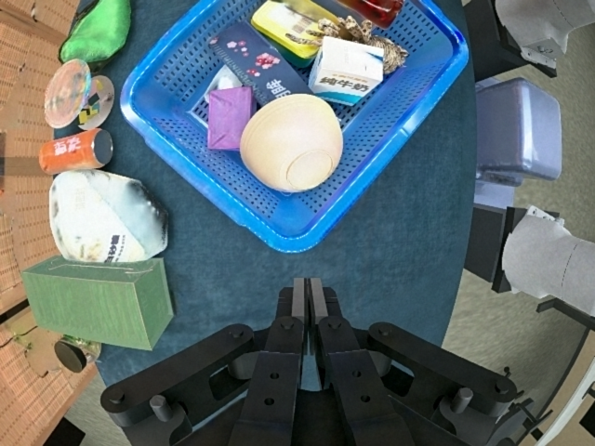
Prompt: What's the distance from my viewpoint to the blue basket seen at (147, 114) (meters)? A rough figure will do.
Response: 0.22 m, roughly.

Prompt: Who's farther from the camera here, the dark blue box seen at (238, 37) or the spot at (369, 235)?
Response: The spot at (369, 235) is the farther one.

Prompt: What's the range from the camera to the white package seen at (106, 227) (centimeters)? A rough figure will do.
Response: Its depth is about 29 cm.

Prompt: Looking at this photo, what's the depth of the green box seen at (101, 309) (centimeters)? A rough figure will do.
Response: I'd say 25 cm.

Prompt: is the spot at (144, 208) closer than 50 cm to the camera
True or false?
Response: true

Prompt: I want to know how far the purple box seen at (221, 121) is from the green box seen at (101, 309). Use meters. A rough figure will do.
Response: approx 0.28 m

